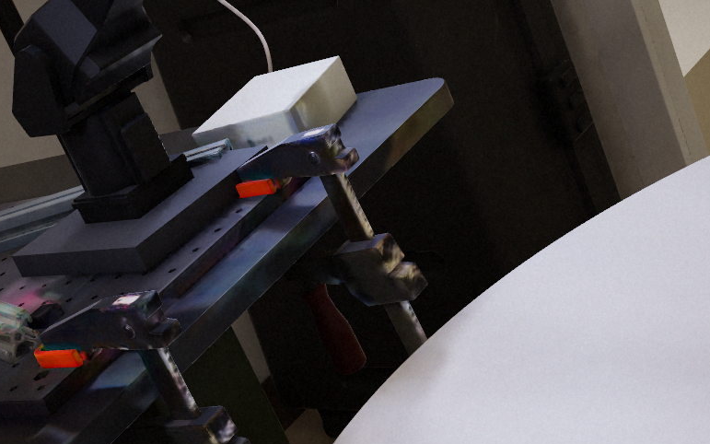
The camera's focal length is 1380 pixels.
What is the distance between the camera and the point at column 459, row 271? Around 204 centimeters.
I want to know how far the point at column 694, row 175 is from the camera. Looks like 101 centimeters.
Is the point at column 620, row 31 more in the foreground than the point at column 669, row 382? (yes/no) no
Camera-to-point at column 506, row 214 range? Its depth is about 200 centimeters.
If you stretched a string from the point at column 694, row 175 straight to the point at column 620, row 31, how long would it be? My estimate is 121 centimeters.
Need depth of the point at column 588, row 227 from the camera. Looks like 100 centimeters.
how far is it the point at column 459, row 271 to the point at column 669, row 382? My estimate is 127 centimeters.
